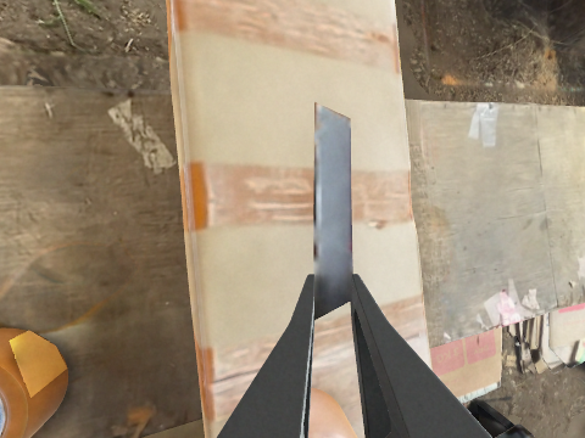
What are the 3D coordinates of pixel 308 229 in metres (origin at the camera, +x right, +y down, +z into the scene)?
(0.013, 0.007, 0.175)

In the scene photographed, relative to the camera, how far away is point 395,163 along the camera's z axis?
7.73 inches

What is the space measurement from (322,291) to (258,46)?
0.550 ft

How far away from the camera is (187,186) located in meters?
0.162

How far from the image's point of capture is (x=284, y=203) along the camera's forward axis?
0.171 meters

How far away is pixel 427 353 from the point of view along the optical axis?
19.6 cm

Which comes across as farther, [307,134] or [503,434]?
[503,434]

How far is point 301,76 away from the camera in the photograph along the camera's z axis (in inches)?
6.99

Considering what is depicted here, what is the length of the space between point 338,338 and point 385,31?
25.1 cm

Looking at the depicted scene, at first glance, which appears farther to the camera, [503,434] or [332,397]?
[503,434]

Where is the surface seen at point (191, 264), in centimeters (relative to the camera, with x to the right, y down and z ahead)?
(-6.2, 2.9, 16.2)

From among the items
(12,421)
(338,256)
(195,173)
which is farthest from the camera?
(12,421)

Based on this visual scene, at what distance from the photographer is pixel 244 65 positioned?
16.8 cm

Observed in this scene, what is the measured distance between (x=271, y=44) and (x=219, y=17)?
1.37 inches

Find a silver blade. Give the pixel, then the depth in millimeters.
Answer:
(333, 150), 115 millimeters

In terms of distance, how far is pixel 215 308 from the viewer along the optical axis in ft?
0.519

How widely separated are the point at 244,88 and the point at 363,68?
9.7cm

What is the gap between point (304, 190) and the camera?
175 mm
